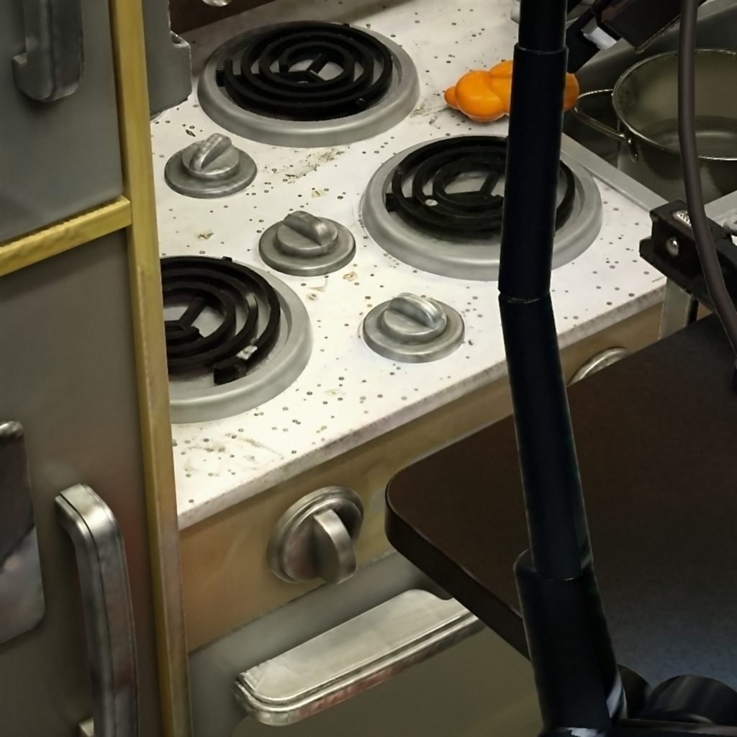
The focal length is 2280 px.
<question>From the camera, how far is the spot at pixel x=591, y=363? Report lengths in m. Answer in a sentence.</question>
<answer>The spot at pixel x=591, y=363 sits about 1.219 meters away.</answer>
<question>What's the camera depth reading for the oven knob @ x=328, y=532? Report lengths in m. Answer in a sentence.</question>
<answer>It's about 1.125 meters away.</answer>
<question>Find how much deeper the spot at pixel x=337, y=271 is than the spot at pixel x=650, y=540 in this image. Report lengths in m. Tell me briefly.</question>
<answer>Around 0.378 meters, I think.</answer>
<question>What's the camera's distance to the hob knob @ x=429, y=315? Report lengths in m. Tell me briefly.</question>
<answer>About 1.176 meters.</answer>
